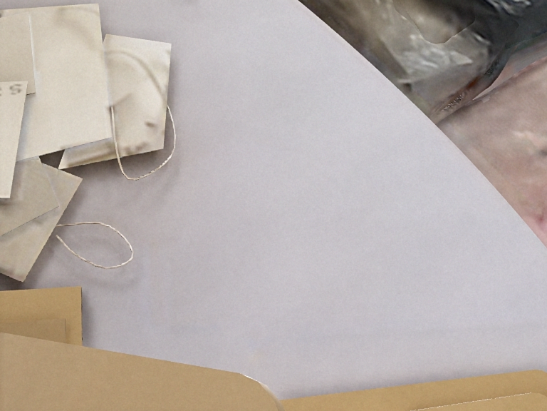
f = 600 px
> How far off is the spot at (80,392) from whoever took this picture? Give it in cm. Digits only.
10.6
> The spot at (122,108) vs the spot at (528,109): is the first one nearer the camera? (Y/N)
Y
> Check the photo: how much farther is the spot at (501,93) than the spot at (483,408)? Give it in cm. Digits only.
26.6
